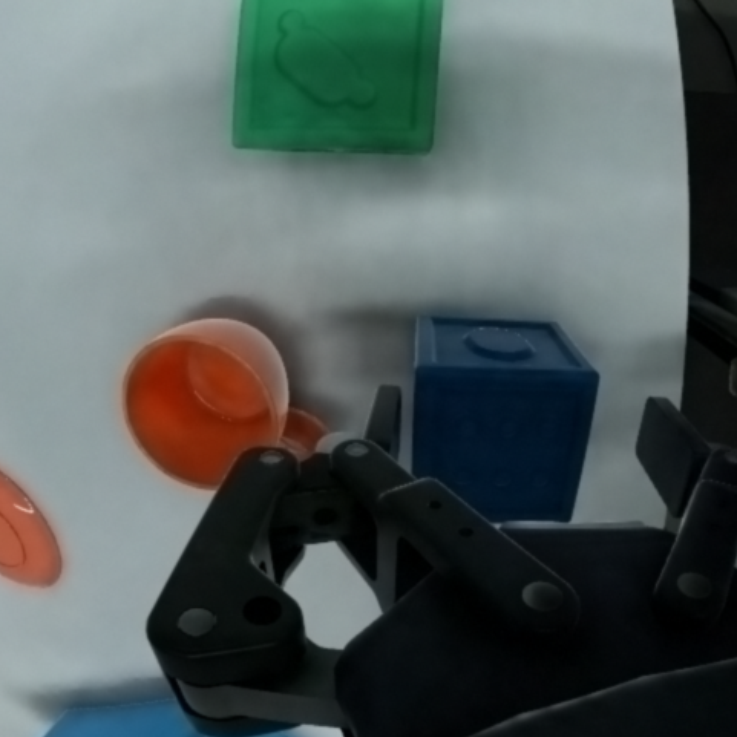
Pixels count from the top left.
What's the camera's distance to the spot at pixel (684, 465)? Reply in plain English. I'd estimate 121mm.
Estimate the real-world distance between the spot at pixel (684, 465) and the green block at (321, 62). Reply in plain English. It's about 141mm.
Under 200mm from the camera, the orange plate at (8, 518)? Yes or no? no
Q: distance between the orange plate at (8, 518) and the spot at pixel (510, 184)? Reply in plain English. Estimated: 312mm.
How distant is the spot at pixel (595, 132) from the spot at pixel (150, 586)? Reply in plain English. roughly 308mm
